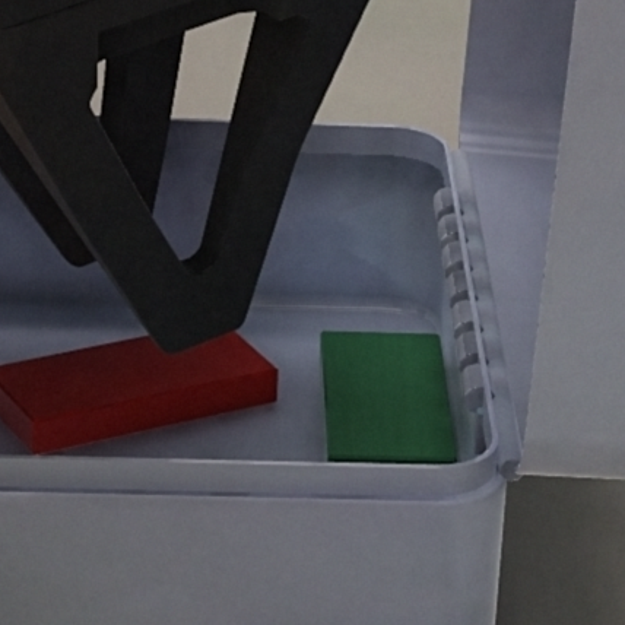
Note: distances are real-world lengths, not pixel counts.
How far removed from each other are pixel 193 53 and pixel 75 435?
0.632 feet

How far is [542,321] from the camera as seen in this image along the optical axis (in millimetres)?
389

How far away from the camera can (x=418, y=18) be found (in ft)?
2.219

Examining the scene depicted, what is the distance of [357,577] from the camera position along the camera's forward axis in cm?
40.6

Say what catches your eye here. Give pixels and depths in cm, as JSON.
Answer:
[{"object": "red domino", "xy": [29, 397], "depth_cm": 47.6}]

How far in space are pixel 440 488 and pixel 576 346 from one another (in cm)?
2.9

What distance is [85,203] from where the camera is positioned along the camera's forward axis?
437 millimetres

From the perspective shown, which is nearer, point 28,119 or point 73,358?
point 28,119

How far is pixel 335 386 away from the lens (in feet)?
1.589

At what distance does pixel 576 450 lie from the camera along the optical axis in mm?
398

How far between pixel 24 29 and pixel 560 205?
0.261 ft

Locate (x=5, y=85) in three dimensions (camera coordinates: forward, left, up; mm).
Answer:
(409, 43, 32)

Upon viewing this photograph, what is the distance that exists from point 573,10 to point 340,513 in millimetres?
135

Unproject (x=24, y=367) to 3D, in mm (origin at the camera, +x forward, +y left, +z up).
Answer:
(486, 48, -9)

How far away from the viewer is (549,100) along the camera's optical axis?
1.671 feet

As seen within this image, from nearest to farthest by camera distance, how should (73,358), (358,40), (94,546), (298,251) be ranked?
1. (94,546)
2. (73,358)
3. (298,251)
4. (358,40)

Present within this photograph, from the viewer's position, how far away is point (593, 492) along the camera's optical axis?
1.574 feet
